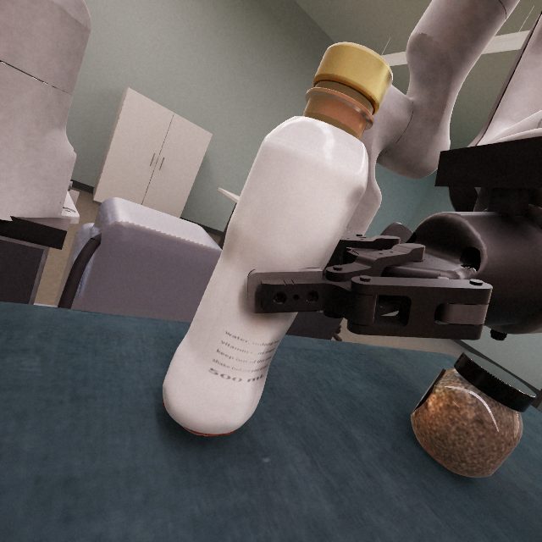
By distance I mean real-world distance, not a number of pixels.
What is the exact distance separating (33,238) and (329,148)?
33.9 centimetres

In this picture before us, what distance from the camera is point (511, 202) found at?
0.182 m

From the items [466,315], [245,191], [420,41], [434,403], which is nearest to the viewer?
[466,315]

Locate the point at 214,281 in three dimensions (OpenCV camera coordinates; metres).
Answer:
(-0.032, 0.006, 0.167)

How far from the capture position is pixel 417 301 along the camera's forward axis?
0.128 metres

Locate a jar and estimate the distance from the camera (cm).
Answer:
(465, 446), 25.9 cm

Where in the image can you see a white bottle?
(330, 157)

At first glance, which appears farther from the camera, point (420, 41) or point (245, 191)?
point (420, 41)

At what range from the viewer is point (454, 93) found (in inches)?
18.65

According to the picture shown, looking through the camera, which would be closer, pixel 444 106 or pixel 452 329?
pixel 452 329

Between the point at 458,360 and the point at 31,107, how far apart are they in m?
0.489

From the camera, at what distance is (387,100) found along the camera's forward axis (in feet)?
1.539

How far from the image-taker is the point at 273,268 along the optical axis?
150 millimetres

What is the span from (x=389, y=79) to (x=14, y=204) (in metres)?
0.360

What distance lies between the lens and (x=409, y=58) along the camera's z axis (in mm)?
488

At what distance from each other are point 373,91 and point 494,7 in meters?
0.467

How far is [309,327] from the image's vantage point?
57.1 cm

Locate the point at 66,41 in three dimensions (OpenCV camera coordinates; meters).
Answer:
(-0.197, -0.221, 0.286)

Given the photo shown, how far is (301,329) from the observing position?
1.844ft
